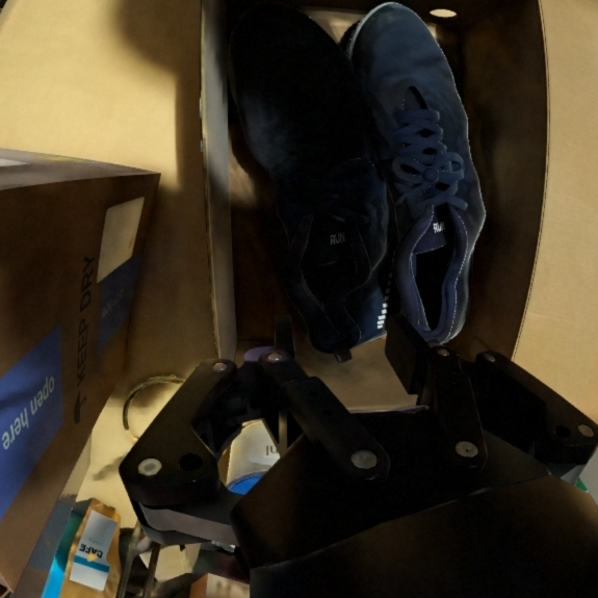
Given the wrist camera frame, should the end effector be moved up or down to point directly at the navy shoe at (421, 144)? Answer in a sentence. Shift up.
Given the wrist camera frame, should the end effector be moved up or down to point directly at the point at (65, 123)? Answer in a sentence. Shift up.
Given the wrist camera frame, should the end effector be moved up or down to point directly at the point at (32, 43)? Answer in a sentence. Shift up.
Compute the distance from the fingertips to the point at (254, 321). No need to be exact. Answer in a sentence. The fingertips are 19 cm from the point at (254, 321).
